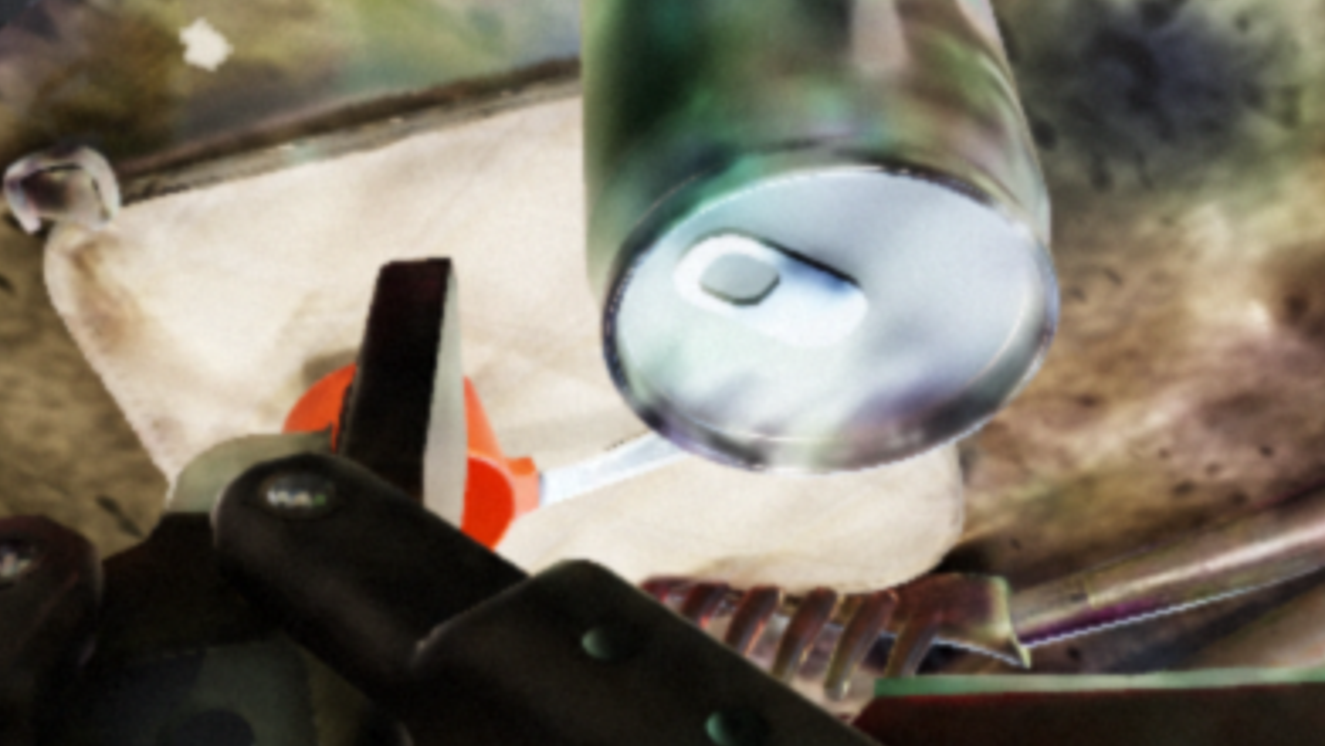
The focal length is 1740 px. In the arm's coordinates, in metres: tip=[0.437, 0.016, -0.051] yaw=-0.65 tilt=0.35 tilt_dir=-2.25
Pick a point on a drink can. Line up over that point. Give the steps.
Drink can: pixel (753, 279)
Going straight down, the gripper lands at: (860, 98)
Gap right in the image: about -0.011 m
Gap up in the image: about -0.022 m
Image right, in the arm's axes = (cos(yaw), sin(yaw)) = (cos(-0.65), sin(-0.65)) = (0.796, -0.605)
Image up, in the arm's axes = (-sin(yaw), cos(yaw)) = (0.605, 0.796)
Move = gap right * image right + gap up * image up = -0.011 * (0.796, -0.605) + (-0.022) * (0.605, 0.796) = (-0.022, -0.011) m
New position = tip + move = (0.437, 0.016) + (-0.022, -0.011) = (0.415, 0.005) m
Length of the move = sqrt((-0.022)^2 + (-0.011)^2) = 0.025 m
Lined up to begin with (within 0.02 m)? 0.025 >= 0.02, so no
